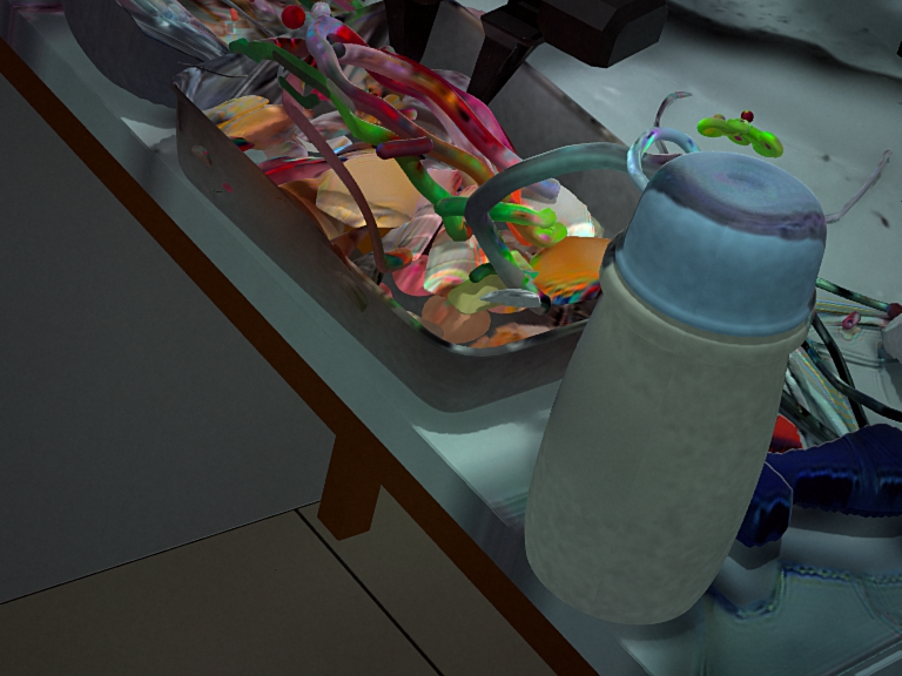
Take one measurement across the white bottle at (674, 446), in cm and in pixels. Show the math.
Actual span ≈ 8.1 cm
Endpoints: (553, 405), (759, 475)
Span in the image = √((759 - 553)² + (475 - 405)²) = 218 px
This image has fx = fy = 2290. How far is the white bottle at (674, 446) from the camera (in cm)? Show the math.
Depth = focal length · actual span / span in the image = 2290 · 8.1 / 218 = 85.1 cm
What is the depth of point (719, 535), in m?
0.865
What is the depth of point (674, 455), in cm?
83.2
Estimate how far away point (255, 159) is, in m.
1.075
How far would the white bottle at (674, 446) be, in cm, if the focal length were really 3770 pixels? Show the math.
Depth = focal length · actual span / span in the image = 3770 · 8.1 / 218 = 140.1 cm
